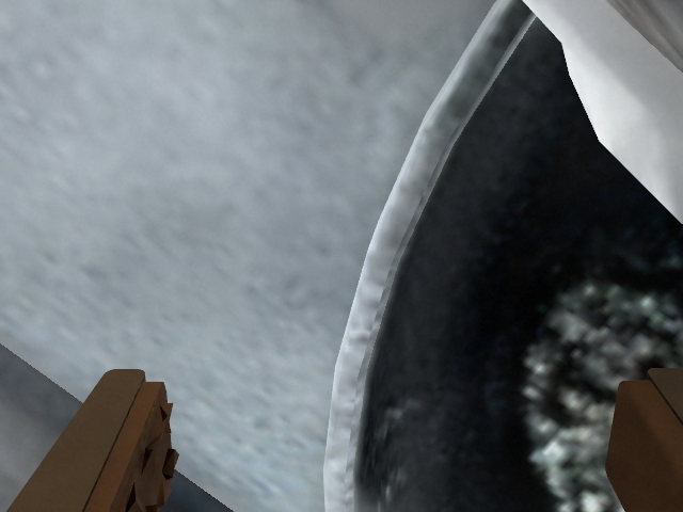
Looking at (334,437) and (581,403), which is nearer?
(334,437)

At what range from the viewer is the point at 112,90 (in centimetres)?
9.5

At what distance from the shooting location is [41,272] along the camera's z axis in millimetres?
102

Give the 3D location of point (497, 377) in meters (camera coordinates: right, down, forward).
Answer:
(0.022, 0.017, 0.103)

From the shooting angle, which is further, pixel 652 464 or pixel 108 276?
pixel 108 276

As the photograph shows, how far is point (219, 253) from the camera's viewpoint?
0.334 ft

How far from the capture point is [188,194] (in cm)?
9.9

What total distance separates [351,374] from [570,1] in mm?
55

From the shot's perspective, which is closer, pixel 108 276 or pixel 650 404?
pixel 650 404

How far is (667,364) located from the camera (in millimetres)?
102

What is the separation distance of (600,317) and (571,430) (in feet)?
0.06

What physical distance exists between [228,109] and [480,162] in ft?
0.11

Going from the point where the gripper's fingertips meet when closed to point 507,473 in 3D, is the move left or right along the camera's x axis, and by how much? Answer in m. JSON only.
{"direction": "right", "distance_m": 0.018}

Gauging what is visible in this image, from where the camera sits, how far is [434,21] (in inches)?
3.84

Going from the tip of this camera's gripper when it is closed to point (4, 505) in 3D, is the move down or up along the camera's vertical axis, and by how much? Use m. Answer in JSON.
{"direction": "down", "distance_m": 0.018}

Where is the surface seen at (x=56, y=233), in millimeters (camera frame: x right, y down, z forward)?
(-38, -3, 100)

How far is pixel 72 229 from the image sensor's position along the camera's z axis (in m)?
0.10

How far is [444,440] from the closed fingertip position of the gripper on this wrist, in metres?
0.03

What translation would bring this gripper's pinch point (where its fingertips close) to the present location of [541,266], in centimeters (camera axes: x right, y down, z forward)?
(2.0, -1.7, 1.6)

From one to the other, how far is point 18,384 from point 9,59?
1.80 inches

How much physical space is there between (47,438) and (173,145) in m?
0.05

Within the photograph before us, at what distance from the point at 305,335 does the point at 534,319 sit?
0.03 metres

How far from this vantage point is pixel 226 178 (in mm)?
99

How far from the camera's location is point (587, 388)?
0.340 feet

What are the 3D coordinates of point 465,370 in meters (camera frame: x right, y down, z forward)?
(0.017, 0.016, 0.103)
